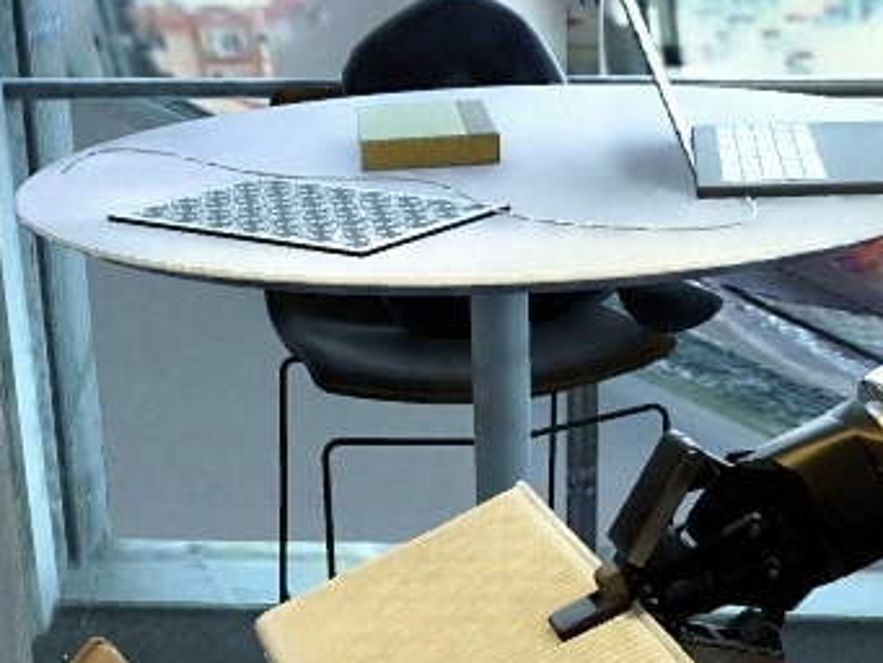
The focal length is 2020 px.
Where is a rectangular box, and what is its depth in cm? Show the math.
Position in the image: (428, 143)
Edge pixels: (357, 139), (496, 131)
Span in the image = √((496 - 357)² + (139 - 131)²) = 139 px
Actual span ≈ 13.6 cm
Distance = focal length × actual span / span in the image = 2020 × 13.6 / 139 = 197.6 cm
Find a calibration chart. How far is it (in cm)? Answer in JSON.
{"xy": [410, 218], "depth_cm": 174.9}
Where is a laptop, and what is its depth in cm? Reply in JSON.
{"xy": [772, 172], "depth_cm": 182.6}
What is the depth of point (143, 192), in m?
1.934
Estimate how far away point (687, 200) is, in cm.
179.2
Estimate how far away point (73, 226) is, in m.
1.808
